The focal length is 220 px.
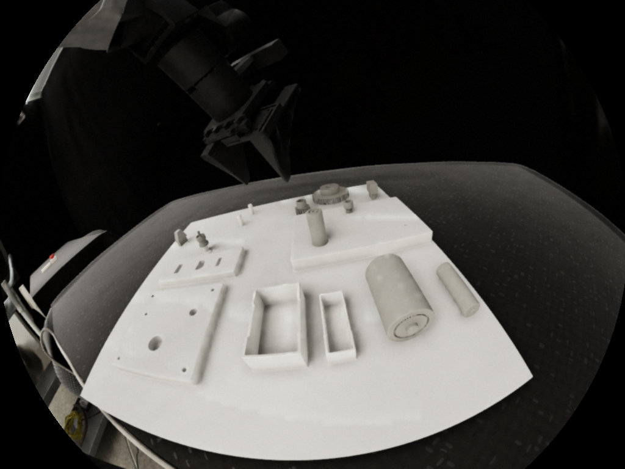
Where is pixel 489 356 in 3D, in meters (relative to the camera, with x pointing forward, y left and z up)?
(0.092, -0.115, -0.080)

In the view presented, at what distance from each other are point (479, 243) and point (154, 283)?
412 millimetres

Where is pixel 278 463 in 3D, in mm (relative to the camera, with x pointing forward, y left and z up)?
(72, 19, -128)

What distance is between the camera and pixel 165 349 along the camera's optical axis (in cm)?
13.7

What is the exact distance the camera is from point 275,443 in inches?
3.17

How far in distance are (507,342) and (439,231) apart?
0.536 feet

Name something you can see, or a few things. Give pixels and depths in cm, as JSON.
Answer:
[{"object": "slim grey cylinder", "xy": [454, 286], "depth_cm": 13.8}, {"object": "large grey cylinder", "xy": [392, 283], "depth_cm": 13.3}, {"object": "large grey gear", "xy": [327, 195], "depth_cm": 35.1}]

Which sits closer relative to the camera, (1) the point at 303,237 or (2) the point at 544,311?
(2) the point at 544,311

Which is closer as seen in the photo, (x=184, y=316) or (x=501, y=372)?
(x=501, y=372)

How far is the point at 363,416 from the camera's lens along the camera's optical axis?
0.089 meters

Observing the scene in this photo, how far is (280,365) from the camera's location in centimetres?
12.2

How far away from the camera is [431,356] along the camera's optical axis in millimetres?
110

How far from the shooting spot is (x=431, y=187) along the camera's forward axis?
35.2 centimetres

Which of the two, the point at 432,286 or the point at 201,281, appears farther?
the point at 201,281

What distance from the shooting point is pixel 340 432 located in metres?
0.083

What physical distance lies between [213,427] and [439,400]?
0.136 m

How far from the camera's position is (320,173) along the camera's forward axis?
53.8 centimetres

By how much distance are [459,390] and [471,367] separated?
1.8 centimetres
